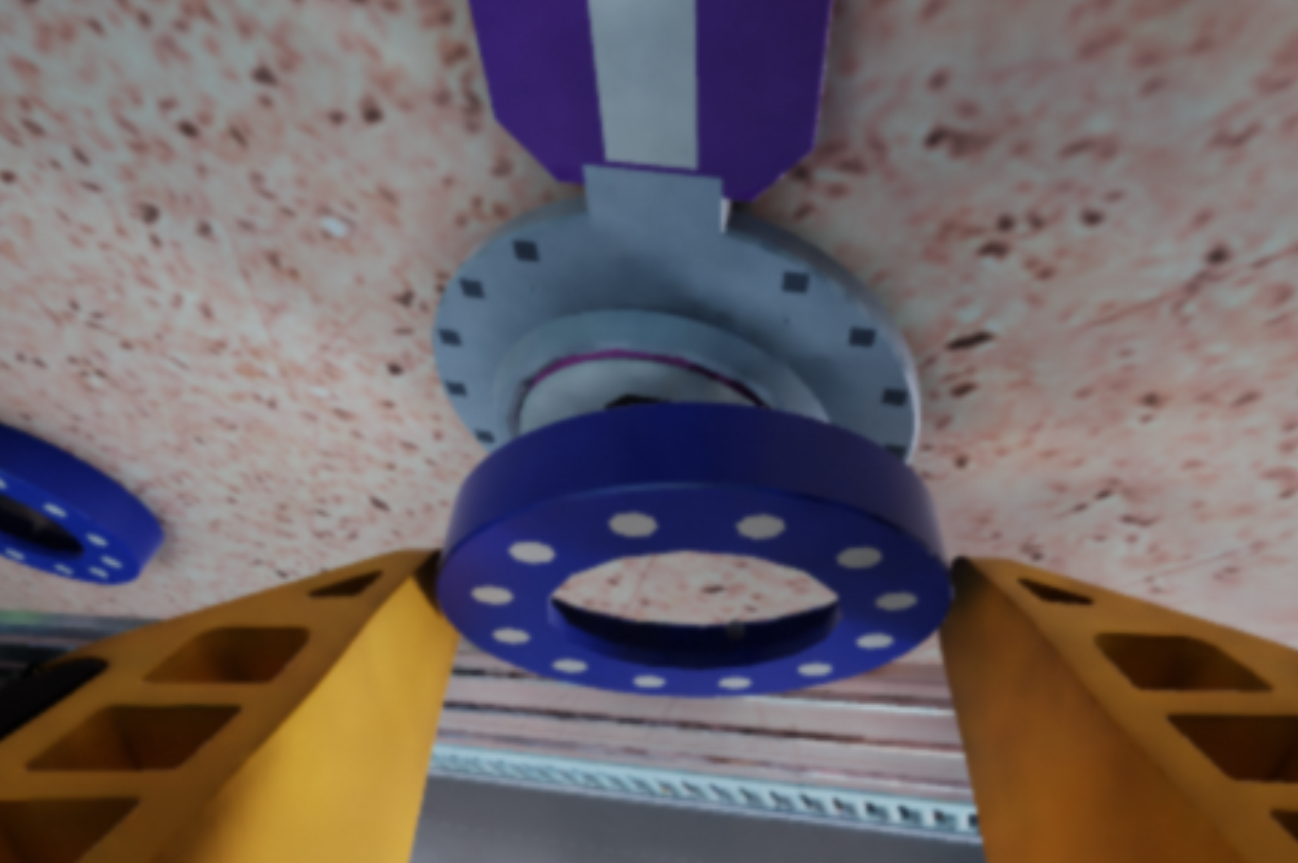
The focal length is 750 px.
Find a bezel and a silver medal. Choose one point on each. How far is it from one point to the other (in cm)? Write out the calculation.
Bezel: pixel (487, 594), depth ~ 8.6 cm
Silver medal: pixel (671, 46), depth ~ 7.1 cm
Difference in the image plane ~ 6.0 cm
Depth difference = 8.6 - 7.1 = 1.5 cm
Total distance = sqrt(difference in the image plane**2 + depth difference**2) = sqrt(6.0**2 + 1.5**2) = 6.2 cm
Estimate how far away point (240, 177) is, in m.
0.100
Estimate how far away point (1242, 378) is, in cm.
9.3
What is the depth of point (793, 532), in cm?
7.4
